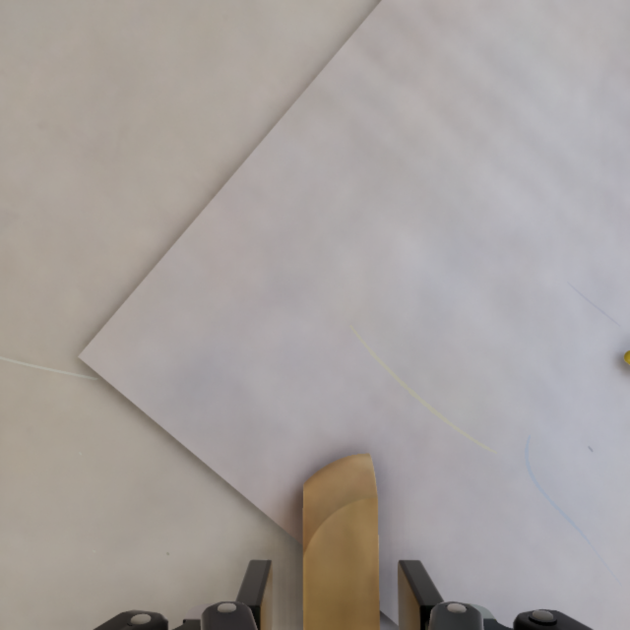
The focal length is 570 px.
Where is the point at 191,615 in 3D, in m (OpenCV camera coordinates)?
(-0.031, 0.075, 0.141)

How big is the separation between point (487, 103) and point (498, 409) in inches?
4.40

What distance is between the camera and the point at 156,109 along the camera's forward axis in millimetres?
212

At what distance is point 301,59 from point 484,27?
0.228 feet

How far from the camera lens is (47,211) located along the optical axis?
20.8 cm

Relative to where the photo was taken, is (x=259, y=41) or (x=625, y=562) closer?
(x=625, y=562)

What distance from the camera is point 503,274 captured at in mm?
202

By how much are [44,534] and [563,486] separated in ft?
0.59

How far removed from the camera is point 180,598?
19.4 cm

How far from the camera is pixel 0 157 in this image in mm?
210

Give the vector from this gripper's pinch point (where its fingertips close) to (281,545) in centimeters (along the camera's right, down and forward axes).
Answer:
(-1.8, -0.7, 1.8)

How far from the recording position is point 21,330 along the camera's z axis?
203 mm

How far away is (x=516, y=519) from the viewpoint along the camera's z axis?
0.635ft

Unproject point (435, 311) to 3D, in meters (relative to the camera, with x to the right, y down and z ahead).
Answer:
(0.043, -0.001, 0.201)

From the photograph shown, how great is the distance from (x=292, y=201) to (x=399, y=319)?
57 mm

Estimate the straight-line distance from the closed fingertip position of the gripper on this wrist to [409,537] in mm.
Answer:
33

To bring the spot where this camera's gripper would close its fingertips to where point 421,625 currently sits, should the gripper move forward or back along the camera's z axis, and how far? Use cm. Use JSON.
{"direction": "back", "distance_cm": 3.8}

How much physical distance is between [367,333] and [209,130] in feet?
0.31

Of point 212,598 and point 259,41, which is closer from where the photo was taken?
point 212,598

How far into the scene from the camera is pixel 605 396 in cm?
19.8

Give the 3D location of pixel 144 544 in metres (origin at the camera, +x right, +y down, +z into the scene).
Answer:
(-0.059, 0.079, 0.195)

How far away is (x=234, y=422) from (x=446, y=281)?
0.09 metres

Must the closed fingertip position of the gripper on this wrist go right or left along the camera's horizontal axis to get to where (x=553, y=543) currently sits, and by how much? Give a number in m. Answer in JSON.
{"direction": "right", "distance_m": 0.075}

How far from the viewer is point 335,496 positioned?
176mm
